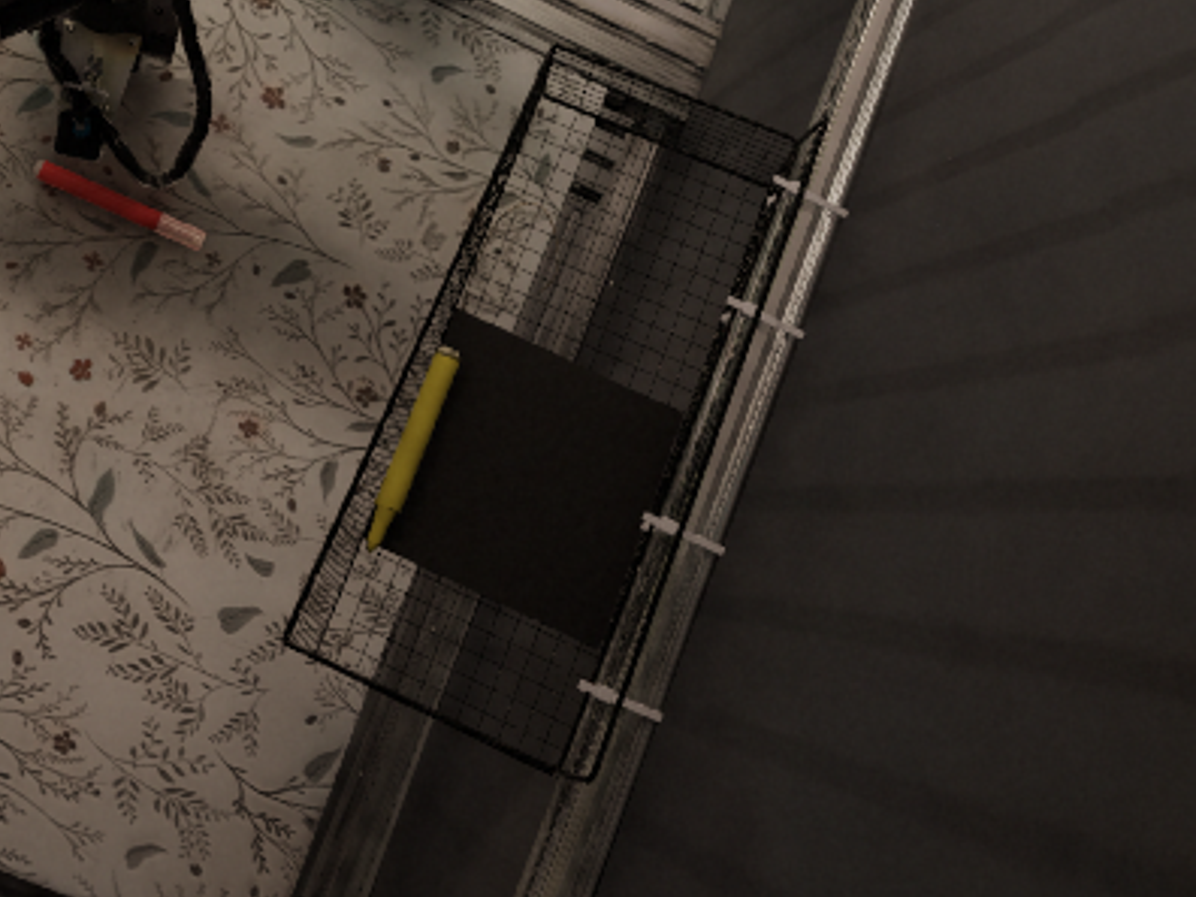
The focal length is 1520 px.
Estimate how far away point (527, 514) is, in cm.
84.7
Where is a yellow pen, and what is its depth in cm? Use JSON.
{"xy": [409, 457], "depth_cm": 83.9}
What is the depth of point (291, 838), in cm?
107.2
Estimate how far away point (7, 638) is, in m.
1.055
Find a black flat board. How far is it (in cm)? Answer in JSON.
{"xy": [560, 530], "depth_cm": 84.5}
